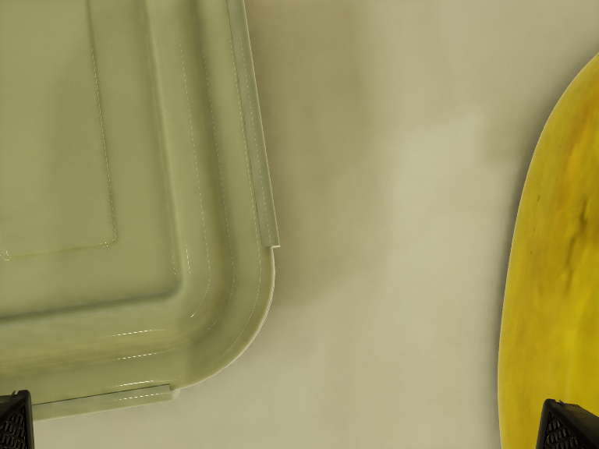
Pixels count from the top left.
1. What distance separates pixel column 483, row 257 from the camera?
224 millimetres
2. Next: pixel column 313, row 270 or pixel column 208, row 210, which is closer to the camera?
pixel column 208, row 210
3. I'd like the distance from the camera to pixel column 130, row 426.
217 millimetres
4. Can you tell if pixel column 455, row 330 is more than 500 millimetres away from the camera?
no
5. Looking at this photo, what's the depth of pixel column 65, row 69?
167 millimetres
